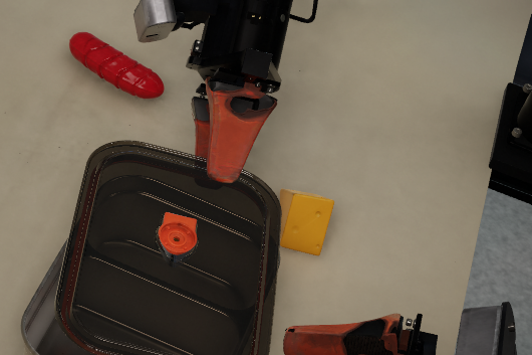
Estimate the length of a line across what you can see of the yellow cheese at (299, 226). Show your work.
Actual size ≈ 5.0 cm
Edge pixels: (294, 250), (308, 193)
Apparent size = √((308 − 294)² + (250 − 193)²) = 59 px
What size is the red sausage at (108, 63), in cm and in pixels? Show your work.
Actual size ≈ 9.6 cm
Edge pixels: (69, 40), (161, 95)
Apparent size = √((161 − 69)² + (95 − 40)²) = 107 px
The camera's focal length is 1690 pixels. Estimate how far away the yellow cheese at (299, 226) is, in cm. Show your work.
Distance from the camera = focal length × actual size / apparent size = 1690 × 5.0 / 59 = 143.2 cm
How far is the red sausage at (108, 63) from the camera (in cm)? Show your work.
Distance from the camera = focal length × actual size / apparent size = 1690 × 9.6 / 107 = 151.6 cm
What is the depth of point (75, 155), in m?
1.404
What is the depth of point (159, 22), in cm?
126.3
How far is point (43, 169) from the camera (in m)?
1.381
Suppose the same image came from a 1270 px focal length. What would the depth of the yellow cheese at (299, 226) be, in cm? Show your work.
Distance from the camera = focal length × actual size / apparent size = 1270 × 5.0 / 59 = 107.6 cm
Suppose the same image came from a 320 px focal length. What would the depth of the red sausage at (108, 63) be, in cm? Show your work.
Distance from the camera = focal length × actual size / apparent size = 320 × 9.6 / 107 = 28.7 cm
